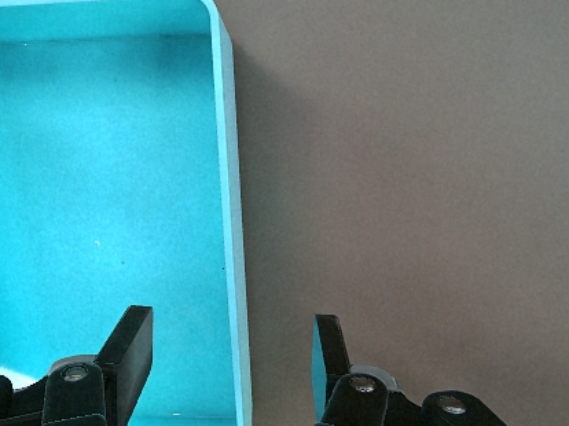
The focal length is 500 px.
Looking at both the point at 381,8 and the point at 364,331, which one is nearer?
the point at 381,8

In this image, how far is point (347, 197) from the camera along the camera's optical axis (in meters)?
0.364

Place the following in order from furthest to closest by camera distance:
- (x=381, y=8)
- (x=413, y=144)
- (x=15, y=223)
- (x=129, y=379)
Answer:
(x=15, y=223) → (x=413, y=144) → (x=381, y=8) → (x=129, y=379)

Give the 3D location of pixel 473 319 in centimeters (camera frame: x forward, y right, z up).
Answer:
(38.4, 14.2, -8.0)

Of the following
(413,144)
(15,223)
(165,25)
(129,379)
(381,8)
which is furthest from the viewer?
(15,223)

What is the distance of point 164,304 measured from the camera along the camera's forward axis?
388 mm

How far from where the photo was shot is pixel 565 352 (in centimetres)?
38.7

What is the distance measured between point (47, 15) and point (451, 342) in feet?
1.152

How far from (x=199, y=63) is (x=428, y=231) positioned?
20.1 cm

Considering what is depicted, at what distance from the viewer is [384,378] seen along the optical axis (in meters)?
0.121

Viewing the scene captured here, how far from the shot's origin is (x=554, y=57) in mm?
333

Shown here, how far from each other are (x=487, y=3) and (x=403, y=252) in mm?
177

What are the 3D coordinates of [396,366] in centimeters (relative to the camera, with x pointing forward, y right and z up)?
(39.8, 8.7, -12.0)

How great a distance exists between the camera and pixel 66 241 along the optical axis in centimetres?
37.8

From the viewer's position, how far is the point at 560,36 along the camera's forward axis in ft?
1.080

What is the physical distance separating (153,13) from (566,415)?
41.7cm

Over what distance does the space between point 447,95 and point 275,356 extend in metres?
0.234

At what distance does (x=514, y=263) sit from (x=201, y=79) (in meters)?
0.260

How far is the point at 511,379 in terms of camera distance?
0.395m

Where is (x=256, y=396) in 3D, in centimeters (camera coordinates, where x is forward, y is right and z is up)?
(41.1, -2.3, -14.9)

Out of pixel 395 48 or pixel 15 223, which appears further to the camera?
pixel 15 223

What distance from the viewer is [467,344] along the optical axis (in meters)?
0.390

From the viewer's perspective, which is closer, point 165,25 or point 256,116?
point 165,25
